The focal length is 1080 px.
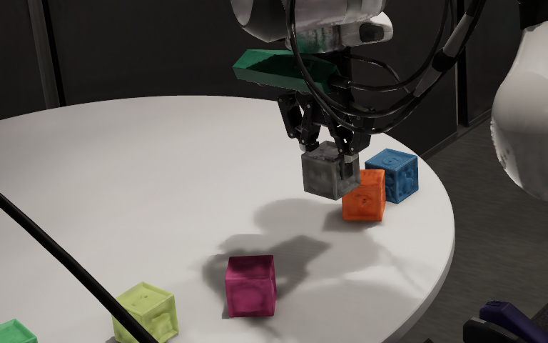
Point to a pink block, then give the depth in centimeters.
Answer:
[252, 295], 127.0 centimeters

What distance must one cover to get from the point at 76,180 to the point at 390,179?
49.8 cm

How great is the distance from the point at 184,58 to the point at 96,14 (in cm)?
29.0

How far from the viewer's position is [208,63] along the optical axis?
2.544 m

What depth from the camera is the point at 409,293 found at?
1.302 meters

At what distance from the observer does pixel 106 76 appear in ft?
7.566

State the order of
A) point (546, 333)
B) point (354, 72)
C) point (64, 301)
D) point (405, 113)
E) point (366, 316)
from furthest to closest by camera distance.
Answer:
1. point (354, 72)
2. point (64, 301)
3. point (366, 316)
4. point (546, 333)
5. point (405, 113)

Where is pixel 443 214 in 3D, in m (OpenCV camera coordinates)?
(0.231, 0.058, 1.477)

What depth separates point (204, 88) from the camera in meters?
2.552

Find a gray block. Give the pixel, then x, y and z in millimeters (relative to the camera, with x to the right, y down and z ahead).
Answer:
(325, 159), at (66, -15, 1382)

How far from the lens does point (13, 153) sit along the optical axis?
1790 mm

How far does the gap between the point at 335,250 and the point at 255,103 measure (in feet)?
1.818

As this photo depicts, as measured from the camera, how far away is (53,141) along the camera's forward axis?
1.823 meters

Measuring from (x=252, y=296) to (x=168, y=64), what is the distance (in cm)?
125.1

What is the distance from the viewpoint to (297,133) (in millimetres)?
1411

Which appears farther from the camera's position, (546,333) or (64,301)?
(64,301)

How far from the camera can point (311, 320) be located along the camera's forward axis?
1.267 meters

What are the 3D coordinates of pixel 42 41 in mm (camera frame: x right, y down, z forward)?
(-468, -262, 2187)

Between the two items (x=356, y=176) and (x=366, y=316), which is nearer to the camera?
(x=366, y=316)
